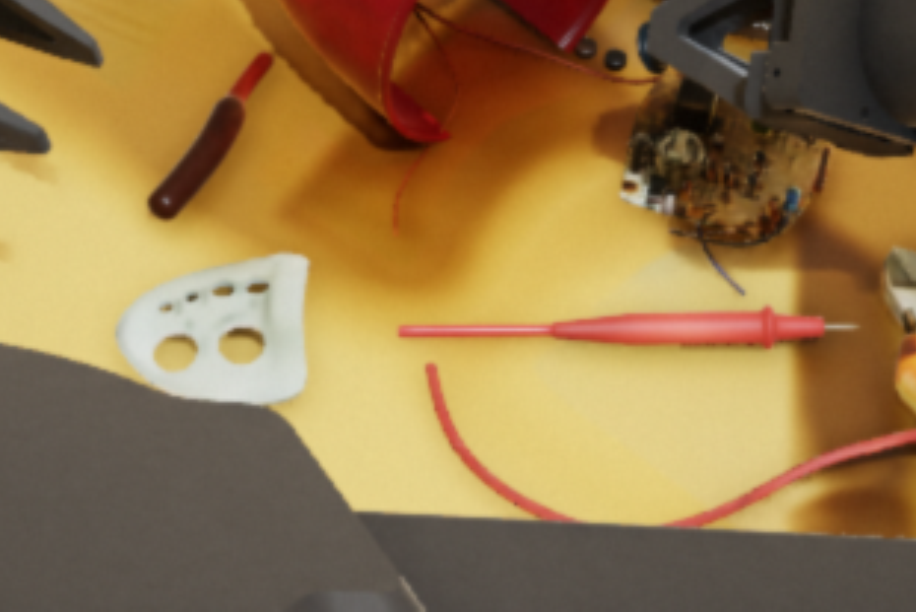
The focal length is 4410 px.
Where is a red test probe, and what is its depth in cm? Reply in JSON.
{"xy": [760, 332], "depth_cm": 142.4}
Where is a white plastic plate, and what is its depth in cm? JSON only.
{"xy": [276, 314], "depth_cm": 141.5}
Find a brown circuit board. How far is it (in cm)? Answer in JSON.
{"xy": [760, 181], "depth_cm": 148.2}
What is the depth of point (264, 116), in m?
1.497
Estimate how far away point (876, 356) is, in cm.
143.3
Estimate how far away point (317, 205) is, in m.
1.468
